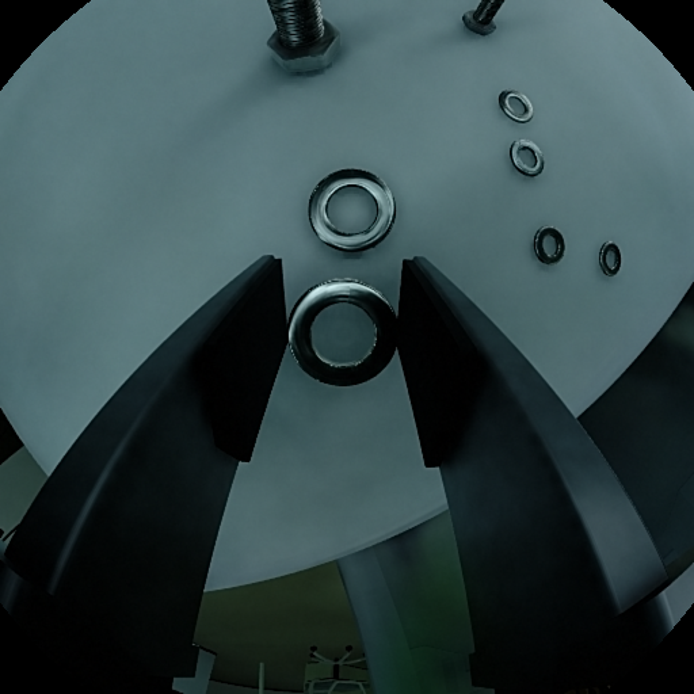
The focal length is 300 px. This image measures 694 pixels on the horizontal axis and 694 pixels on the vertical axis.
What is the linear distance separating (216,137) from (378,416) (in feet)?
0.517

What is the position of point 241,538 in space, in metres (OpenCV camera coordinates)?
(-0.079, 0.143, 0.181)

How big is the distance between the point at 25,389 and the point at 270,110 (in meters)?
0.295

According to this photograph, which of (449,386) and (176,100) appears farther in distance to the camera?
(176,100)

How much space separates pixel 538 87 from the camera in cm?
8.9

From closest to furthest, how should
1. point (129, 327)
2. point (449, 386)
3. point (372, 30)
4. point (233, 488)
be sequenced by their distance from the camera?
point (449, 386) → point (372, 30) → point (129, 327) → point (233, 488)

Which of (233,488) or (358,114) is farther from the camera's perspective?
(233,488)

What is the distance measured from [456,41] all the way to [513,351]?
0.164 meters

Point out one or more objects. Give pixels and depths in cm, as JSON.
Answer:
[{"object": "large metal washer", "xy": [374, 361], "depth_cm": 9.8}, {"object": "large silver bolt", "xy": [309, 39], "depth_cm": 7.5}]

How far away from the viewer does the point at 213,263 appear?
0.403ft

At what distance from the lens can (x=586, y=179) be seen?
4.10 inches

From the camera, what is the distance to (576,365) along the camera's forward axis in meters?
0.136

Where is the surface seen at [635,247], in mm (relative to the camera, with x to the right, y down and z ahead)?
(176, -61, 113)

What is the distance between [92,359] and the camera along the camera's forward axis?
139 millimetres

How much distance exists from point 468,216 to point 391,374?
0.081 m

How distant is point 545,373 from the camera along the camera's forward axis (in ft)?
0.450

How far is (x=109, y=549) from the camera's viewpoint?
0.017m

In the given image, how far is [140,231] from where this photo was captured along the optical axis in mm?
117
